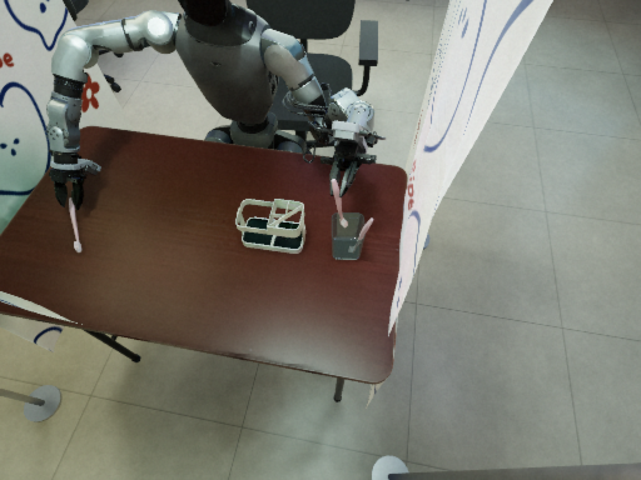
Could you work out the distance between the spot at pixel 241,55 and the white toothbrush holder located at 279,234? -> 39.8 centimetres
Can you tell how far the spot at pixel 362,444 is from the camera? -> 139.4 centimetres from the camera.
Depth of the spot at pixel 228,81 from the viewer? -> Estimated at 90.3 centimetres.
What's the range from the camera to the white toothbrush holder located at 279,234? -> The depth is 88.3 centimetres.
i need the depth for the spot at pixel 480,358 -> I'd estimate 155.0 centimetres.
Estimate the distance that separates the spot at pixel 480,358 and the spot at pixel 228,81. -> ~135.8 centimetres
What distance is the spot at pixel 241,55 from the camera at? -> 84.5 centimetres or so.
